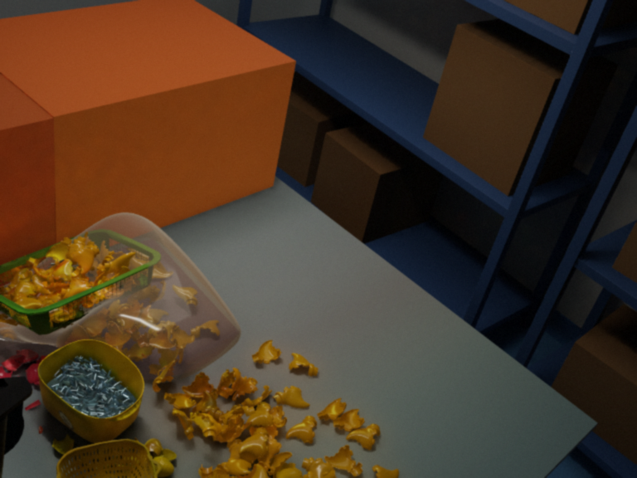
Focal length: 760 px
Measure the yellow mesh basket located at (153,474) to the yellow shell fragments located at (65,256), straight line.

My estimate is 2.0 feet.

Checking: how far is the yellow shell fragments located at (65,256) from my camera right now?

It's about 5.7 feet away.

what's the real distance the green basket located at (36,323) to the spot at pixel (299,278)

Around 2.3 feet.

The spot at pixel (65,13) is how far from the camera?

Around 6.8 feet.

Which object, the yellow mesh basket located at (153,474) or the spot at pixel (251,46), has more distance to the camera?

the spot at pixel (251,46)

